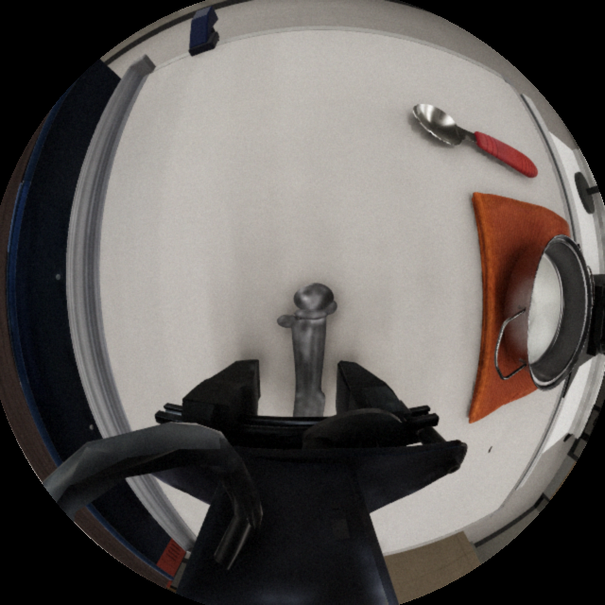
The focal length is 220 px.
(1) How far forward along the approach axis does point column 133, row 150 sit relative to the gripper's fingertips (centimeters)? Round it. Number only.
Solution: 2
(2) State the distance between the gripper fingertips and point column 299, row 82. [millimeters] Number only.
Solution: 197
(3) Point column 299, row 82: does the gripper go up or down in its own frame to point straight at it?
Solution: up
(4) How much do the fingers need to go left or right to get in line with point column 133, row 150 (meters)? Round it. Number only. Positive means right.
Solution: -0.14
